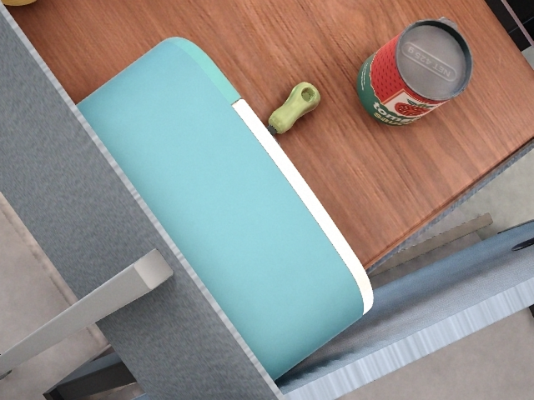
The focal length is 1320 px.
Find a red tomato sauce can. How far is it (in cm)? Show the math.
Pixel: (413, 88)
Edges: (361, 102), (466, 41)
Size in pixels = √((466 − 361)² + (102 − 41)²) = 121 px
Physical size ≈ 10.0 cm
Distance from the camera = focal length × physical size / size in pixels = 1320 × 10.0 / 121 = 109.1 cm
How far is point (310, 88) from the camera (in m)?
1.047
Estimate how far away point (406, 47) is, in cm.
101.5
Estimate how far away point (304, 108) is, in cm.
104.3
